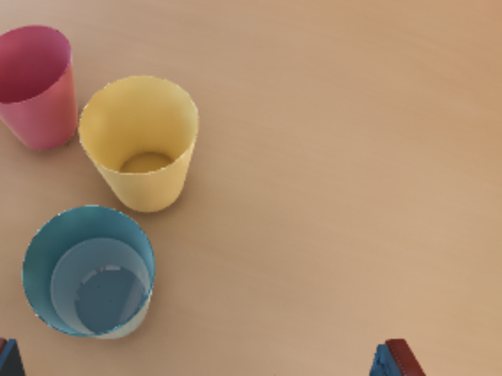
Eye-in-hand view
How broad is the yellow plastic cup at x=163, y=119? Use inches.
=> 2.9 inches
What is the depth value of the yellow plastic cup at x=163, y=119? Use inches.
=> 13.5 inches
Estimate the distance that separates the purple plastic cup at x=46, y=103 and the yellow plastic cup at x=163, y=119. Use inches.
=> 3.3 inches
